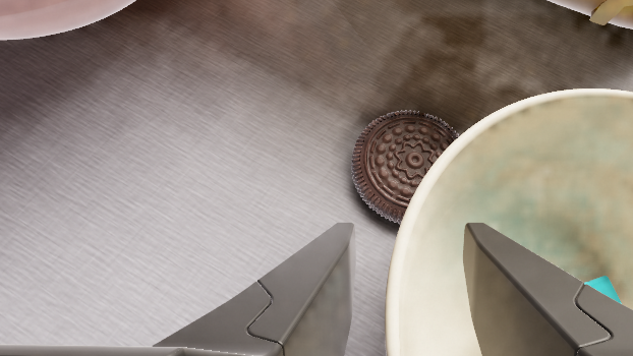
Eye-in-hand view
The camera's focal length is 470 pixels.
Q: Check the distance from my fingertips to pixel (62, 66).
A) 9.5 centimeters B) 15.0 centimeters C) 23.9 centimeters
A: B
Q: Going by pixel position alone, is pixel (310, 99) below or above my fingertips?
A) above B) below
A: A
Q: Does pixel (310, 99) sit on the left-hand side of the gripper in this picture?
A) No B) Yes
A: B
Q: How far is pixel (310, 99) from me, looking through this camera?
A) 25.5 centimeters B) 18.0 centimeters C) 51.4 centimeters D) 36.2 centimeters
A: B
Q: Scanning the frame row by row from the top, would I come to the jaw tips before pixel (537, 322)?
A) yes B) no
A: A
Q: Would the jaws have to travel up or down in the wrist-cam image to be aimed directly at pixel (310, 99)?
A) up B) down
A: A
